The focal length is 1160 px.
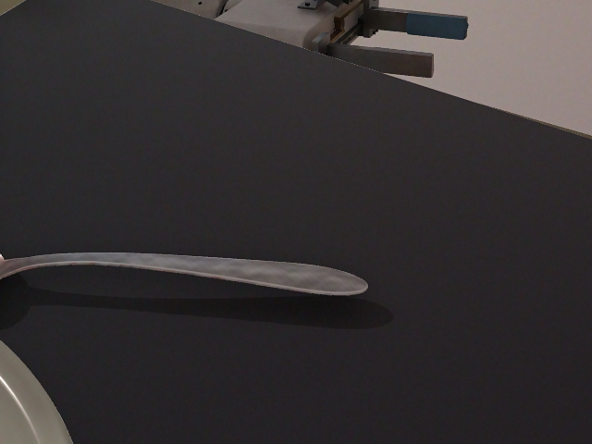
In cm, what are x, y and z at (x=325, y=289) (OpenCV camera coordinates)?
(1.1, 2.6, 44.6)

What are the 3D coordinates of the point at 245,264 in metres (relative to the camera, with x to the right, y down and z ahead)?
(-0.019, 0.016, 0.446)

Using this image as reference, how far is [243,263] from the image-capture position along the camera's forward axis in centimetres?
44.7

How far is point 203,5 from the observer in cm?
105.1

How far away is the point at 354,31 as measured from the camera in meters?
1.063

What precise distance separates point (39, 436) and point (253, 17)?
74.5cm

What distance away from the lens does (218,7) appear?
3.457 ft

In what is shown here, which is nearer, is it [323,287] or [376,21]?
[323,287]

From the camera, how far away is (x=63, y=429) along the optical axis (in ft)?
0.973

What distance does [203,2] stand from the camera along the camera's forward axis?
1.052 m

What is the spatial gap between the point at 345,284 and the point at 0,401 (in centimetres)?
17.5

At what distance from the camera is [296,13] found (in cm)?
101.1

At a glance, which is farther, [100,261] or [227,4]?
[227,4]

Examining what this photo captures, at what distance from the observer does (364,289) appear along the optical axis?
454mm

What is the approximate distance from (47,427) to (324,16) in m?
0.749

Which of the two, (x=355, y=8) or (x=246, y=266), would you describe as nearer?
(x=246, y=266)
